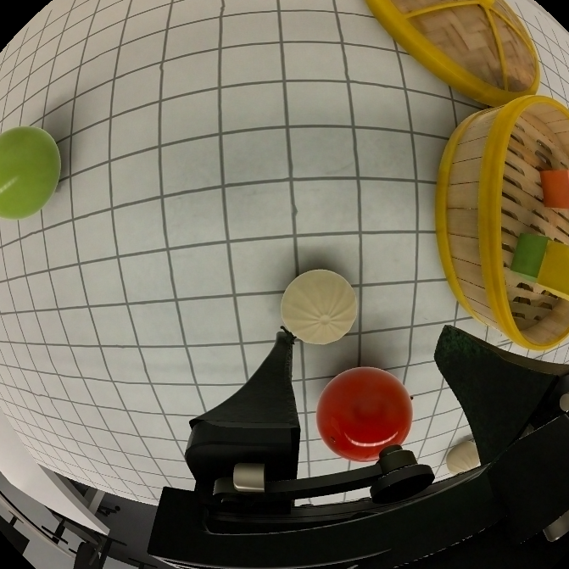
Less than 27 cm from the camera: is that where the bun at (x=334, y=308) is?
yep
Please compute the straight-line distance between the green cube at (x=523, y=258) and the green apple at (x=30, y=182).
38.4 cm
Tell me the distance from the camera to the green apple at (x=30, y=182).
11.6 cm
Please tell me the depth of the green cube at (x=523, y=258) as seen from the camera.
14.6 cm
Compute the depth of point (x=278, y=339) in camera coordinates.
10.2 cm
